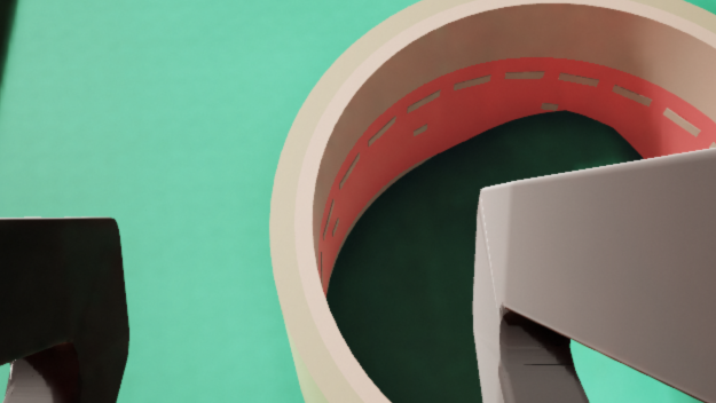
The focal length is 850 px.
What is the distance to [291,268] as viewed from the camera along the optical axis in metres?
0.117

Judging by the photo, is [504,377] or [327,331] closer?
[504,377]

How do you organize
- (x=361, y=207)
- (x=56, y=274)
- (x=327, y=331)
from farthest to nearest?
(x=361, y=207) > (x=327, y=331) > (x=56, y=274)

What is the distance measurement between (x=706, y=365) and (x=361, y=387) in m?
0.080

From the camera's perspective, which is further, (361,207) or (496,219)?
(361,207)

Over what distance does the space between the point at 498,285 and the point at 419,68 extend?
79 mm

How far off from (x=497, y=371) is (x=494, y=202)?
0.014 meters

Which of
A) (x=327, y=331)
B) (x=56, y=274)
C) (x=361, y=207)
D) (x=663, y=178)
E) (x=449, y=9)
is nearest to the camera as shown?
(x=663, y=178)

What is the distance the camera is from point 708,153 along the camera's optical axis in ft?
0.104

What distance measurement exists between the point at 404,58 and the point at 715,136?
0.056 m

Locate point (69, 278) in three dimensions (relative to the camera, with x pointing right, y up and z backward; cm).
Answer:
(-2.3, -0.6, -6.8)

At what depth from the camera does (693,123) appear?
14.8 centimetres

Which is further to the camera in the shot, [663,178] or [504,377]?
[504,377]

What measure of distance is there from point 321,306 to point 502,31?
0.193 feet

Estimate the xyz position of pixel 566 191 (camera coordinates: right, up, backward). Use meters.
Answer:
(0.012, 0.001, -0.049)

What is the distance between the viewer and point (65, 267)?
0.067m

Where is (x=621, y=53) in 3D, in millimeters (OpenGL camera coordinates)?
(45, 25, -145)

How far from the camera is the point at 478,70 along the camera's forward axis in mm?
151

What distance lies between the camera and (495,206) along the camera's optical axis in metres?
0.070

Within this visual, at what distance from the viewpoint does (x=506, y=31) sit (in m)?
0.143

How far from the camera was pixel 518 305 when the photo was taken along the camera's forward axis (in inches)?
2.43

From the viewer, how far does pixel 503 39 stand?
0.145m
